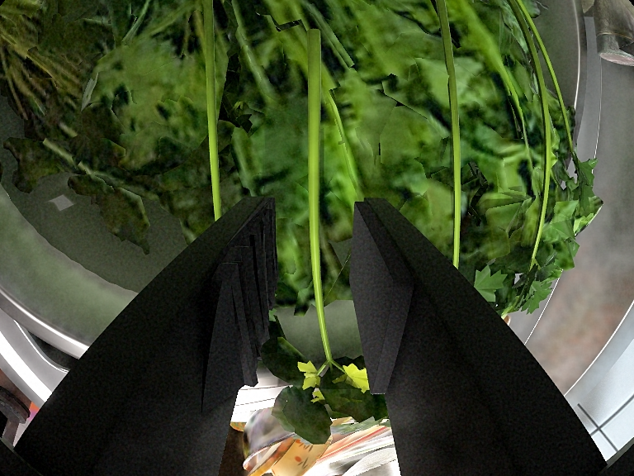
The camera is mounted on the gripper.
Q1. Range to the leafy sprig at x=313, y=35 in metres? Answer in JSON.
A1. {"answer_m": 0.068}

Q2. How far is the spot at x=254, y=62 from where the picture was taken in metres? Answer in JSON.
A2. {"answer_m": 0.095}

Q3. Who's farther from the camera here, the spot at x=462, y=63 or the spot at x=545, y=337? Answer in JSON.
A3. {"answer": "spot at x=545, y=337"}

